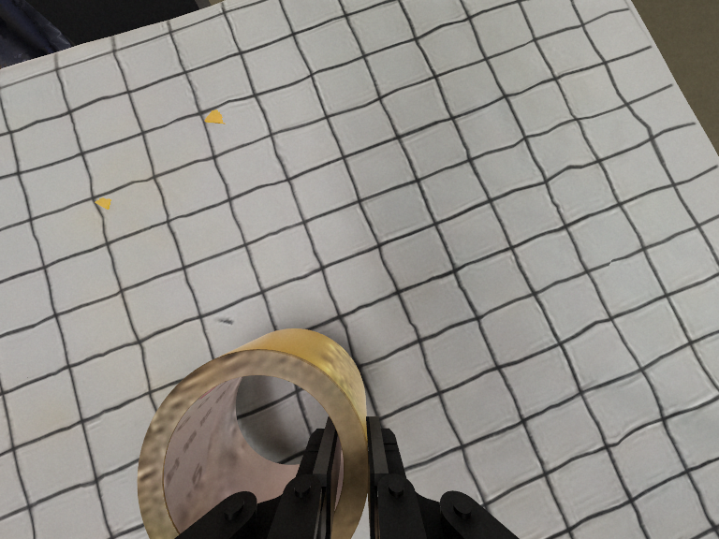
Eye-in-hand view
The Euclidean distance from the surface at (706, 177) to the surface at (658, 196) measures 4.5 cm.
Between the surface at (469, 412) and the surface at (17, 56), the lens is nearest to the surface at (469, 412).
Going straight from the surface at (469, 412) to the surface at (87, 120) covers 36.9 cm.
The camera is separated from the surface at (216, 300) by 15.5 cm.
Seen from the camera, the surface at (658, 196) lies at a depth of 16.6 cm.
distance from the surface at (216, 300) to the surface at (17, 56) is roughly 44.3 cm
